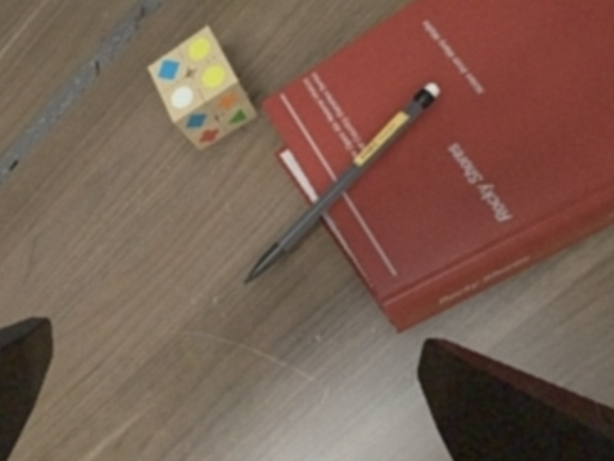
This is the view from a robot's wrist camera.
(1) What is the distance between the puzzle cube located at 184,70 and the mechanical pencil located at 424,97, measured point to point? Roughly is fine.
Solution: about 0.15 m
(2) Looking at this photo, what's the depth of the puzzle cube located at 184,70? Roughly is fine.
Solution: about 0.31 m
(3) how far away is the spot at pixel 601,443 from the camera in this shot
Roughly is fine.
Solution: about 0.07 m
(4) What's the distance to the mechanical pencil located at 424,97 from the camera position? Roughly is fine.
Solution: about 0.28 m
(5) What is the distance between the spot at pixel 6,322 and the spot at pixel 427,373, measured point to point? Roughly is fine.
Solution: about 0.36 m
